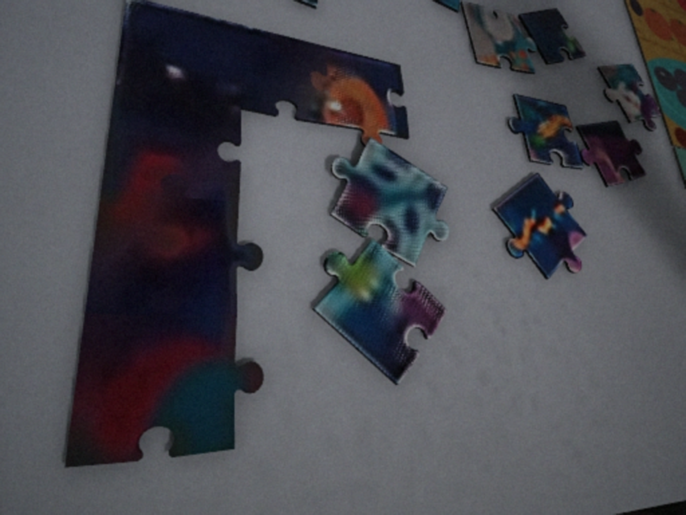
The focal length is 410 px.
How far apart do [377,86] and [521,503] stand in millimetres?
204

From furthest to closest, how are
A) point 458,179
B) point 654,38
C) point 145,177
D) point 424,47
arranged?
point 654,38
point 424,47
point 458,179
point 145,177

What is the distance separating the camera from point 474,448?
17.3cm

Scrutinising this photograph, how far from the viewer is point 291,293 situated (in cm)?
16.5

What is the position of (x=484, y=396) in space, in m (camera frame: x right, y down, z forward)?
(0.063, 0.061, 0.182)

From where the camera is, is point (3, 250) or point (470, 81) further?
point (470, 81)

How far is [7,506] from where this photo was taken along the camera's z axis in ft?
0.380

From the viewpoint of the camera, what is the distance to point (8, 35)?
15.6 centimetres

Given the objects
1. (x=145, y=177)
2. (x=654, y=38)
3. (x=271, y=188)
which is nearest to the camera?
(x=145, y=177)

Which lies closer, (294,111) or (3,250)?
(3,250)

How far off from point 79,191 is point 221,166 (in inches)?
2.02

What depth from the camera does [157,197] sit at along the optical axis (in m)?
0.155

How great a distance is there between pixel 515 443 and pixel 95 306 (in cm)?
17.6

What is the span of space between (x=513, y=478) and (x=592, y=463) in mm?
47

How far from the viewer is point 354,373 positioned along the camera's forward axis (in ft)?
0.538

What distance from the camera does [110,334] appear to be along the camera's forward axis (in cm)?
13.6

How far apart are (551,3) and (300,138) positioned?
25.0cm

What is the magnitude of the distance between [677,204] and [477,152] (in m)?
0.167

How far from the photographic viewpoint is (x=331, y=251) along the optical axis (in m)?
0.177

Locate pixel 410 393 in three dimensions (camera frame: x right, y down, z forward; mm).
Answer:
(28, 56, 170)

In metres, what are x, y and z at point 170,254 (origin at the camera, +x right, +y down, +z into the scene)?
(-0.063, -0.001, 0.151)

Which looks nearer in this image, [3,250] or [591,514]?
[3,250]

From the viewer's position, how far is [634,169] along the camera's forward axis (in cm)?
27.4
